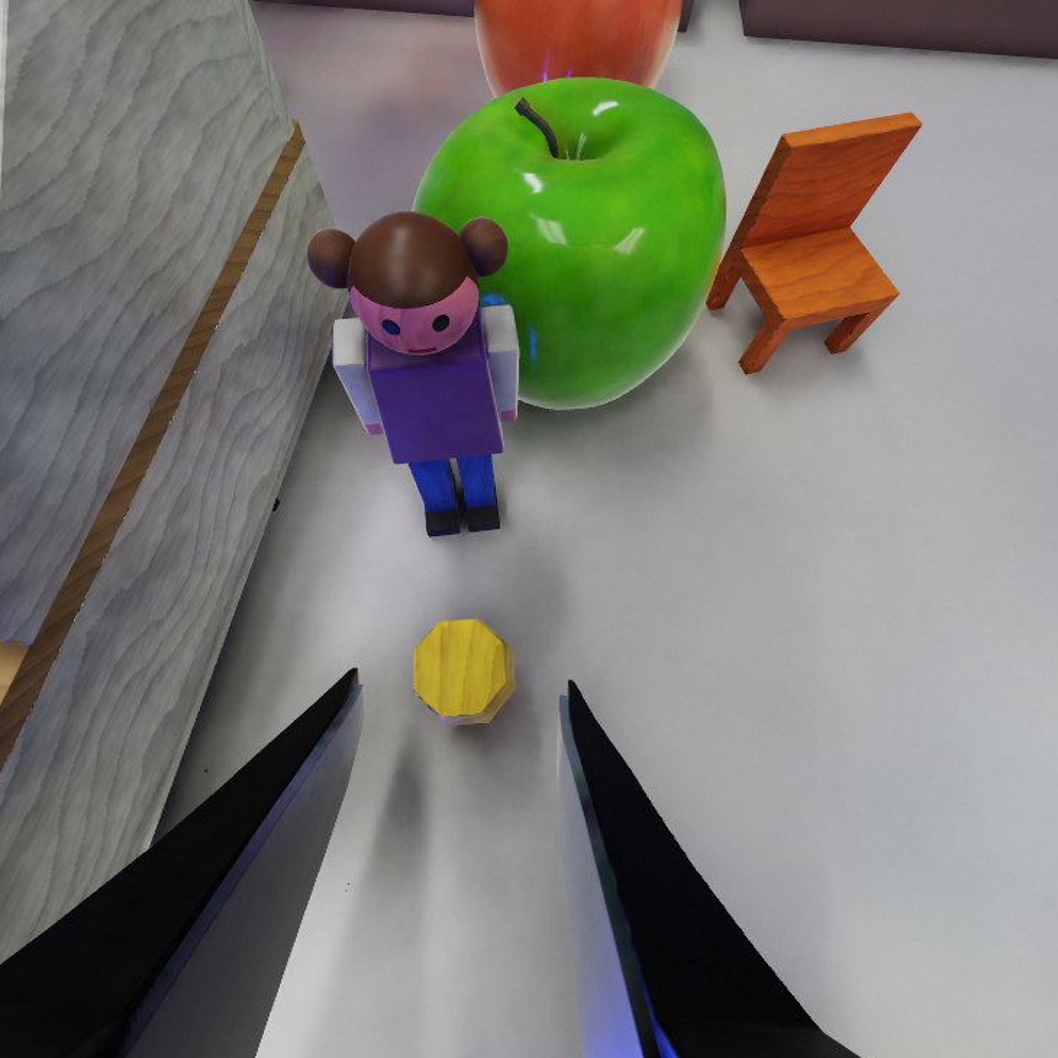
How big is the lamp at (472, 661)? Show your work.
Actual span ≈ 1.9 cm
Endpoints: (430, 708), (497, 634)
Apparent span = √((497 - 430)² + (708 - 634)²) = 100 px
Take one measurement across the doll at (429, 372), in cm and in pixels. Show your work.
Actual span ≈ 3.1 cm
Endpoints: (342, 383), (518, 362)
Apparent span = √((518 - 342)² + (383 - 362)²) = 177 px
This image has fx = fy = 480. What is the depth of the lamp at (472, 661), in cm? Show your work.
Depth = focal length × actual span / apparent span = 480 × 1.9 / 100 = 9.1 cm
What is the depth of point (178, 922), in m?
0.05
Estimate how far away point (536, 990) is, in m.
0.11
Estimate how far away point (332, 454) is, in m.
0.15
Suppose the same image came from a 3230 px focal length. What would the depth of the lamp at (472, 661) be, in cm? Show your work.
Depth = focal length × actual span / apparent span = 3230 × 1.9 / 100 = 61.4 cm
